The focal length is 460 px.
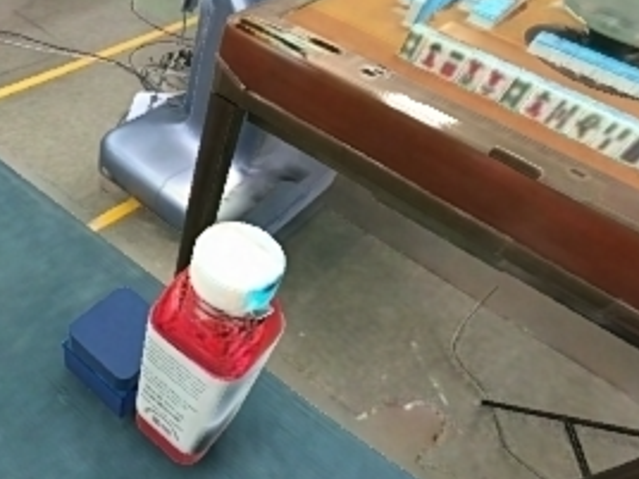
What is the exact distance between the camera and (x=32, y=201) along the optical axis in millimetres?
412

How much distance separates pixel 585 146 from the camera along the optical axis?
837mm

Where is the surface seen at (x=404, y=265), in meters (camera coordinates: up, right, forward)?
(-0.115, 0.218, 1.723)

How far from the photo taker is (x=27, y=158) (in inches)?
56.98

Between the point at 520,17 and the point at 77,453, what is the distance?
3.720ft

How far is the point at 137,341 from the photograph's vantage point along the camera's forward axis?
0.961ft

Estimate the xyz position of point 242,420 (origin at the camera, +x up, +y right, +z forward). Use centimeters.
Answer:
(-14.3, -6.3, 34.4)

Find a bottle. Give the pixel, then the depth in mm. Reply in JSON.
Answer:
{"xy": [203, 370], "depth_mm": 217}

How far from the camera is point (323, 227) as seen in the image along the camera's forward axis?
172.0cm

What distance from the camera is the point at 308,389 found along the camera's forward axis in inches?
49.12

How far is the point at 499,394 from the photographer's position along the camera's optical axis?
148.2cm

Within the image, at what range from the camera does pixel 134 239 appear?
137.7 centimetres

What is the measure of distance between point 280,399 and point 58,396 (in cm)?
17.7
